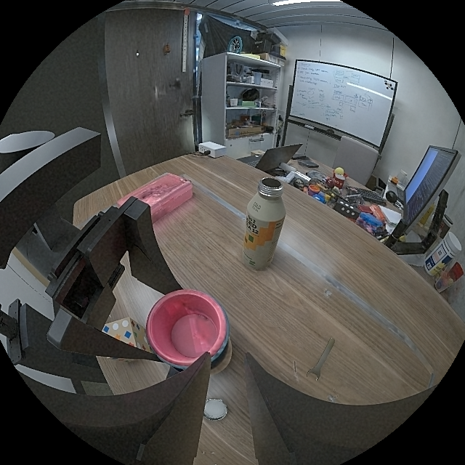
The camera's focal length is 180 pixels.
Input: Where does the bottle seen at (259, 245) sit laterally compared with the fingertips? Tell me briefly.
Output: Estimate: 4.9 cm right.
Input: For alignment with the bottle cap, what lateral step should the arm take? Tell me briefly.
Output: 2.5 cm left to line up with the bottle cap.
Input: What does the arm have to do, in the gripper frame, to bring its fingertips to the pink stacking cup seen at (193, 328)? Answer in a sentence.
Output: The hand-frame displacement from the fingertips to the pink stacking cup seen at (193, 328) is 3.9 cm left, 4.6 cm down and 6.1 cm forward.
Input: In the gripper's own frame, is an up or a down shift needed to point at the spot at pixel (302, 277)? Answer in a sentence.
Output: In the tool frame, the vertical direction toward the spot at pixel (302, 277) is down.
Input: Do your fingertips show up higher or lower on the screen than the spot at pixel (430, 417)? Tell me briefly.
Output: The fingertips are higher in the picture.
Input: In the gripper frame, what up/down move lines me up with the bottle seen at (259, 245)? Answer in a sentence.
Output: In the end effector's frame, the vertical correction needed to align with the bottle seen at (259, 245) is 1.5 cm down.
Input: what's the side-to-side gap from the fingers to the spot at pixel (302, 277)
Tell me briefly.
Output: Approximately 15.0 cm right.
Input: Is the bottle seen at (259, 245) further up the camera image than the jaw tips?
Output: Yes.
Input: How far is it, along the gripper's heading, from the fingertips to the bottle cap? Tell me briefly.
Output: About 0.8 cm along the axis.
